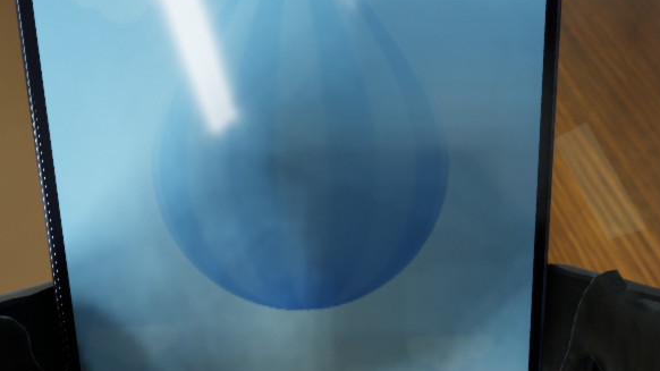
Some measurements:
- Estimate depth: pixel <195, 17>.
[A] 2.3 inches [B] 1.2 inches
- [A] 2.3 inches
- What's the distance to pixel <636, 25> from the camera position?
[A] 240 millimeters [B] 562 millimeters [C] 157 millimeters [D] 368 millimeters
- [C] 157 millimeters
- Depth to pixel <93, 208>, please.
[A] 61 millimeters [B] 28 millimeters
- [A] 61 millimeters
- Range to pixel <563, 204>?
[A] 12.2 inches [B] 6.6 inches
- [B] 6.6 inches
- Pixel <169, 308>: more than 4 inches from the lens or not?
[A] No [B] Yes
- [A] No
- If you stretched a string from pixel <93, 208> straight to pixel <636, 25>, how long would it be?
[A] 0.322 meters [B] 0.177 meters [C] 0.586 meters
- [B] 0.177 meters
